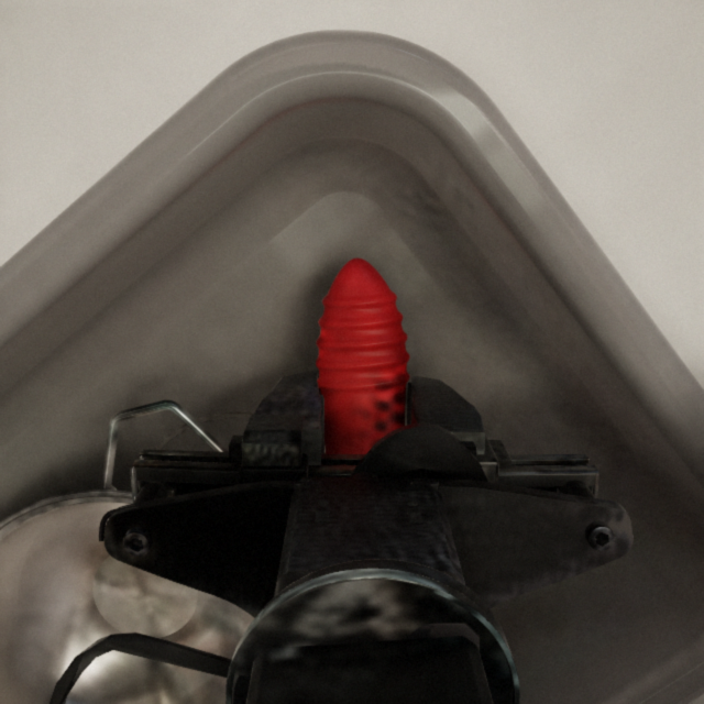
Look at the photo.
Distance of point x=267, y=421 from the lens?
164 millimetres
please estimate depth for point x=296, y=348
222 millimetres
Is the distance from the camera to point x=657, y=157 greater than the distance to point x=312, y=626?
Yes
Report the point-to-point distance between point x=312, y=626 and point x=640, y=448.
136 millimetres
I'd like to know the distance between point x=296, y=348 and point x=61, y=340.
65 millimetres
